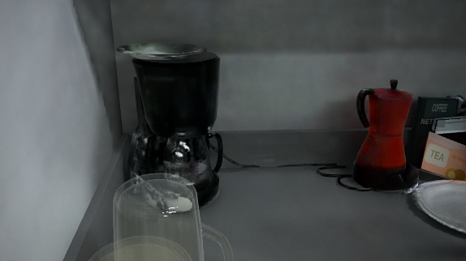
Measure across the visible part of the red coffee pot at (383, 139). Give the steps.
Actual size ≈ 19.9 cm
Edges: (377, 172), (385, 87)
Size in pixels = √((385 - 377)² + (172 - 87)²) = 85 px
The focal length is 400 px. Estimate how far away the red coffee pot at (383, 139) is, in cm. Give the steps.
Depth = focal length × actual size / size in pixels = 400 × 19.9 / 85 = 93.6 cm
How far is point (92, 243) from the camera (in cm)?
65.1
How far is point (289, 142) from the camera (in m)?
1.050
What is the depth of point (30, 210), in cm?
45.6
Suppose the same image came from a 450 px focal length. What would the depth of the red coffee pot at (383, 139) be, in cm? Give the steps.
Depth = focal length × actual size / size in pixels = 450 × 19.9 / 85 = 105.4 cm
